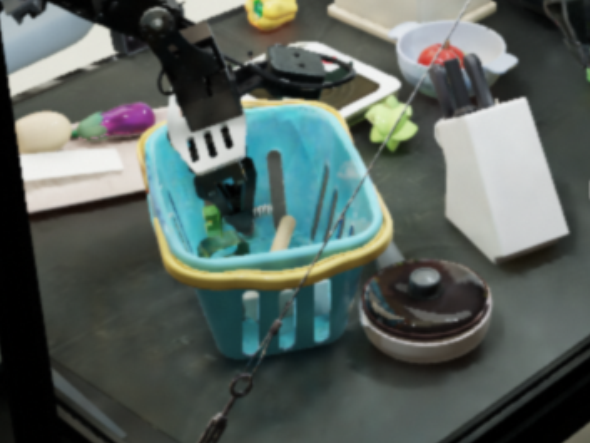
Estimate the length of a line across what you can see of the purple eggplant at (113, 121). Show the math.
True size ≈ 8.0 cm
Opposite edges: (76, 127), (155, 116)
Apparent size = √((155 - 76)² + (127 - 116)²) = 80 px
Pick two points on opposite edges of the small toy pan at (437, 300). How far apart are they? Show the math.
True size ≈ 11.2 cm
Opposite edges: (361, 300), (489, 300)
Apparent size = 489 - 361 = 128 px
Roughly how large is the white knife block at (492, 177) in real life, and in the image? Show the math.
True size ≈ 13.9 cm
Opposite edges: (472, 114), (518, 255)
Apparent size = √((518 - 472)² + (255 - 114)²) = 148 px
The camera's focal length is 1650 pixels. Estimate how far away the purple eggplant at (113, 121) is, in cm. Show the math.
Distance = focal length · true size / apparent size = 1650 · 8.0 / 80 = 165.0 cm
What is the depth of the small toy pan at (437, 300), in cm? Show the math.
Distance = focal length · true size / apparent size = 1650 · 11.2 / 128 = 144.4 cm
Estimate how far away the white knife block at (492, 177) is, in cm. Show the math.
Distance = focal length · true size / apparent size = 1650 · 13.9 / 148 = 155.0 cm
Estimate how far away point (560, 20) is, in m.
1.642
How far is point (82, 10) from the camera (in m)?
1.301
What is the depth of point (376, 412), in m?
1.379
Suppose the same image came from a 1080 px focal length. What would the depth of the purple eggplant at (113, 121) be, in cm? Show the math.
Distance = focal length · true size / apparent size = 1080 · 8.0 / 80 = 108.0 cm
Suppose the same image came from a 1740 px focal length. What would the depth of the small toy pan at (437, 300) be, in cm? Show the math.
Distance = focal length · true size / apparent size = 1740 · 11.2 / 128 = 152.2 cm
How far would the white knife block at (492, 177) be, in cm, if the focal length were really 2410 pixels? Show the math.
Distance = focal length · true size / apparent size = 2410 · 13.9 / 148 = 226.3 cm
